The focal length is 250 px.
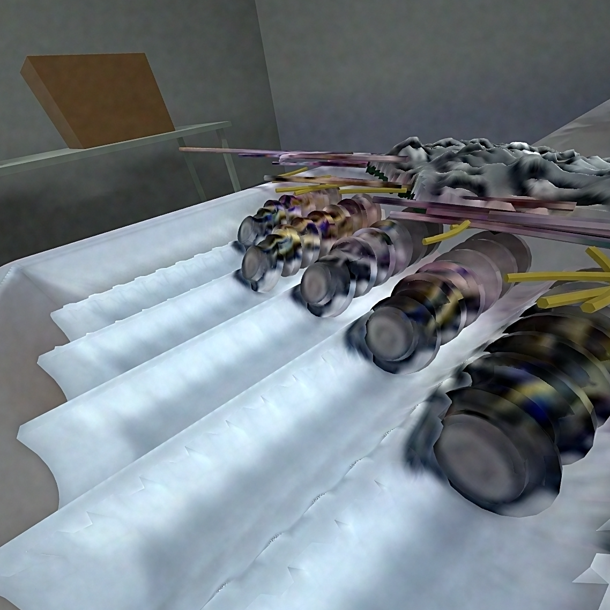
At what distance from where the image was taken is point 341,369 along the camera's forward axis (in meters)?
0.077

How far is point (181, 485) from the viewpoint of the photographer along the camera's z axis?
2.37 inches

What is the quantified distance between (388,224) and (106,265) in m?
0.135

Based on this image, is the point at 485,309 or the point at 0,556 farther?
the point at 485,309

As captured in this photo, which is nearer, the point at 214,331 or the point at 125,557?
the point at 125,557

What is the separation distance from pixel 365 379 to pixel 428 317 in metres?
0.027

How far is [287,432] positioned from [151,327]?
0.071 meters

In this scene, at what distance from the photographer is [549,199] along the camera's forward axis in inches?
2.94

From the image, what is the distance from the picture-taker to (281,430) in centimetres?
6.9

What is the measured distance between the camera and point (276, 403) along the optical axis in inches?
2.71

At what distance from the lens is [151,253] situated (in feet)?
0.436

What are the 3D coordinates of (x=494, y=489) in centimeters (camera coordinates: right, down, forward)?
(3.6, 3.5, 4.6)

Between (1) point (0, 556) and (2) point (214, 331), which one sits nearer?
(1) point (0, 556)

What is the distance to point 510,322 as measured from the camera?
71 millimetres

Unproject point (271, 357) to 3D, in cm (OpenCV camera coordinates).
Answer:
(-1.2, 2.0, 9.4)

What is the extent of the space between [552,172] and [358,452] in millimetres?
110

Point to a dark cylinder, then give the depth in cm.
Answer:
(405, 322), 6.9 cm

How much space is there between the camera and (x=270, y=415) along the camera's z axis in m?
0.067
